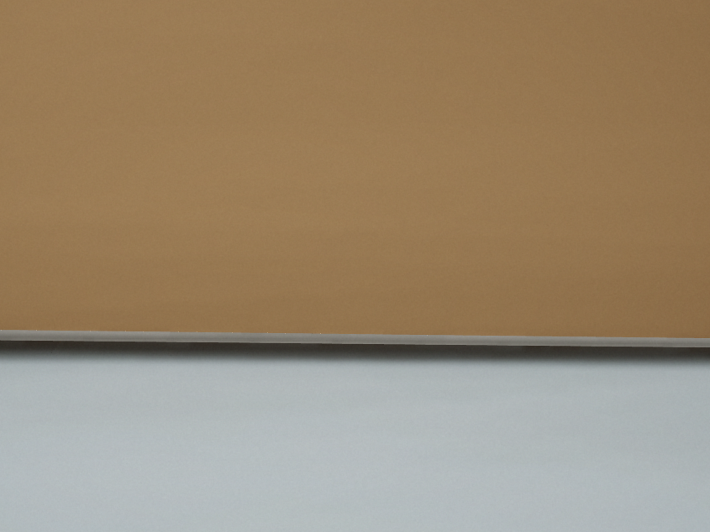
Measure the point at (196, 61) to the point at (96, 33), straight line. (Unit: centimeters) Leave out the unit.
3.5
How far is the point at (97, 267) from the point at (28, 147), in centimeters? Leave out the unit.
4.8
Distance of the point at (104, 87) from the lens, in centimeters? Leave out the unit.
37.9
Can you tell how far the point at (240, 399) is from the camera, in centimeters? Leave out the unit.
37.9
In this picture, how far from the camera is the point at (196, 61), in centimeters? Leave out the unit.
38.5
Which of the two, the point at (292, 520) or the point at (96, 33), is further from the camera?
point at (96, 33)
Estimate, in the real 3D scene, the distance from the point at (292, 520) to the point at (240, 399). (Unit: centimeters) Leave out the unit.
8.8
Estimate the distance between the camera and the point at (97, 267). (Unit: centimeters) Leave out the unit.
39.4
